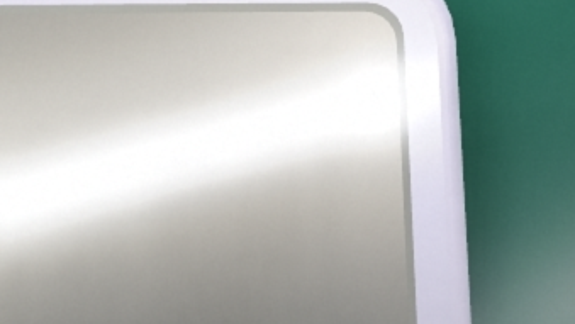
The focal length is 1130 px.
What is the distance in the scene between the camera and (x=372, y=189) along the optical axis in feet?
0.46

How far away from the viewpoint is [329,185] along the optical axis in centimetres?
14.1

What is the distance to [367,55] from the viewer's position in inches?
5.64

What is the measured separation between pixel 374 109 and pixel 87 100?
0.118 feet

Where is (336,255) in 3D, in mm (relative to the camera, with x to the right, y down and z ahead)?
(6, 11, 139)

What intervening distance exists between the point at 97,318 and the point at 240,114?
0.03 m

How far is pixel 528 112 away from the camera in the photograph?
0.575ft

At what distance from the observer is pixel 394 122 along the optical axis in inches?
5.60

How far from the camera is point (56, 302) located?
0.14 meters

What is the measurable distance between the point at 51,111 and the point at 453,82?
0.167ft

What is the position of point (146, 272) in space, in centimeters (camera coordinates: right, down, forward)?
(-1.7, 1.3, 13.7)

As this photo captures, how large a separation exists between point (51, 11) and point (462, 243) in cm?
5.9

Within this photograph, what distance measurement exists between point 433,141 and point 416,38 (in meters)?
0.01

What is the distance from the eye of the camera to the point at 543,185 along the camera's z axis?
17.2 cm

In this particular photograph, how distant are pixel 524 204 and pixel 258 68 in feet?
0.17

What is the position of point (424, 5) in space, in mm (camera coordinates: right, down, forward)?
(18, -20, 145)

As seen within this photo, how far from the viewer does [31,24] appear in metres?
0.14

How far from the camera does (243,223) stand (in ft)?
0.46
